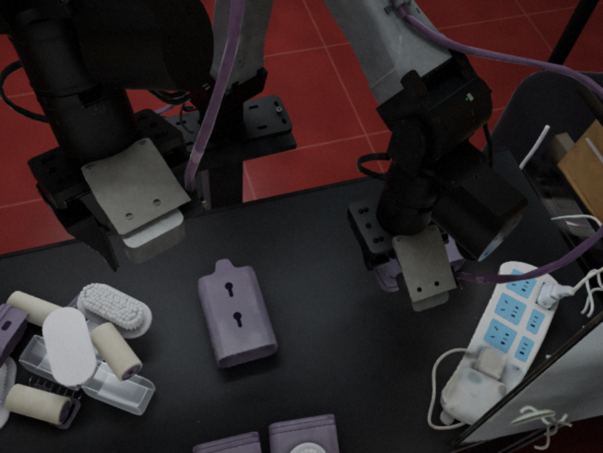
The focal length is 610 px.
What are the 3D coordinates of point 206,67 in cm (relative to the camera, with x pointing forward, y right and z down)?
(38.2, -6.0, -10.0)

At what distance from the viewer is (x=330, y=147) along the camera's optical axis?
1.864 meters

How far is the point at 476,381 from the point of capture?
71.2cm

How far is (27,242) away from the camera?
1.608 meters

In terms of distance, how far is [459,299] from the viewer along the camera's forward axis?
2.678 ft

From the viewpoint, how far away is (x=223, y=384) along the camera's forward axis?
2.393 ft

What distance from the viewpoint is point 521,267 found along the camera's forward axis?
809mm

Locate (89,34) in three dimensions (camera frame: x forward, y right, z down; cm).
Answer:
(35.4, -12.3, -11.2)

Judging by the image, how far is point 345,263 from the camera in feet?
2.720

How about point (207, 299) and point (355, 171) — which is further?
point (355, 171)

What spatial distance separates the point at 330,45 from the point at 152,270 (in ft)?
4.907

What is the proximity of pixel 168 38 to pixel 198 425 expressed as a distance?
49.4 cm

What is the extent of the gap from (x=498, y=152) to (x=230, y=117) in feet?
1.399

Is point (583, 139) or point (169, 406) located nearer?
point (169, 406)

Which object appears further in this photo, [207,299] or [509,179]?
[509,179]

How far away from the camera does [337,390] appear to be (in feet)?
2.420
